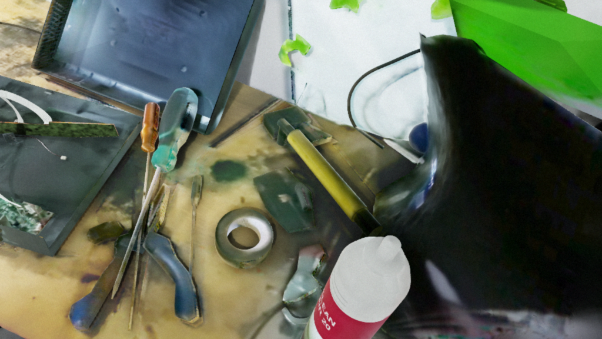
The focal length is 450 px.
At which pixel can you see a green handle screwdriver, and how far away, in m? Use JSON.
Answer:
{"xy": [169, 143], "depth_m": 0.526}

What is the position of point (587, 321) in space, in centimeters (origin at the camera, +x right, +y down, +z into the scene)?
(27.4, 14.6, 42.9)

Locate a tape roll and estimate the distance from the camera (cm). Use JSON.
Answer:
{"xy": [241, 215], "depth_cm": 50.5}

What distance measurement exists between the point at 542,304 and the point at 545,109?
18.5 cm

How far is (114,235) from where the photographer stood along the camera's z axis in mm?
476

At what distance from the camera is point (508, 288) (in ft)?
1.399

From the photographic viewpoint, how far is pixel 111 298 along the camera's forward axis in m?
0.434

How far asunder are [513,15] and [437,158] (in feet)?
0.633

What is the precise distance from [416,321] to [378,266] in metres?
0.189

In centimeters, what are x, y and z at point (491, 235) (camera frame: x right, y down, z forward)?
(18.1, 6.3, 42.5)

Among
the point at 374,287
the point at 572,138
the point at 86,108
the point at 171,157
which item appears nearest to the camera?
the point at 374,287

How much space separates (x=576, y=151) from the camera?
410 mm

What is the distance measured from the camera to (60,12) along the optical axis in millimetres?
612

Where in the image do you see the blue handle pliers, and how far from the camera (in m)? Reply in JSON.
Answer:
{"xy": [156, 248], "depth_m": 0.469}

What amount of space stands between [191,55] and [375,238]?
41.9cm

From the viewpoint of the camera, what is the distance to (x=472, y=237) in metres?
0.427

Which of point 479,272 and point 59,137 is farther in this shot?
point 59,137

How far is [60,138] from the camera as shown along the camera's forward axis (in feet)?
1.788

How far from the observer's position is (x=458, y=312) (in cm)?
43.2

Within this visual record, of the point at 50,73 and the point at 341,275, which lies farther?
the point at 50,73
